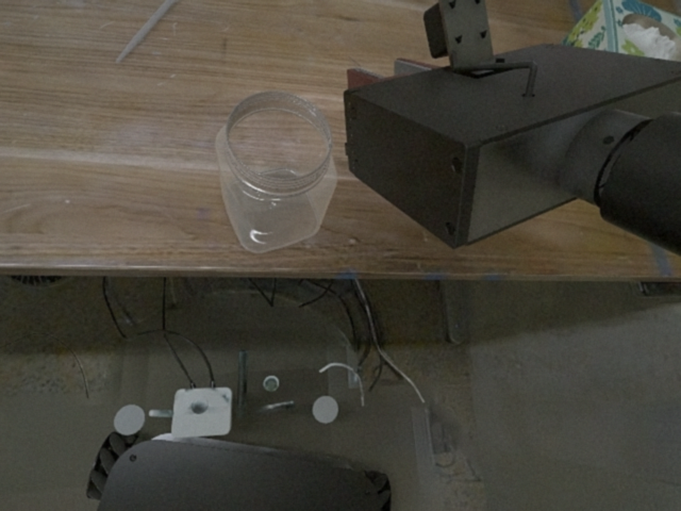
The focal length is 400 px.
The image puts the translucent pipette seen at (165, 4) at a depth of 467mm.
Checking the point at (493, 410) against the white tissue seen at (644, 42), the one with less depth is the white tissue seen at (644, 42).
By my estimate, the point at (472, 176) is 140mm from the camera.
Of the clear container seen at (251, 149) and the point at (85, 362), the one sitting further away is the point at (85, 362).
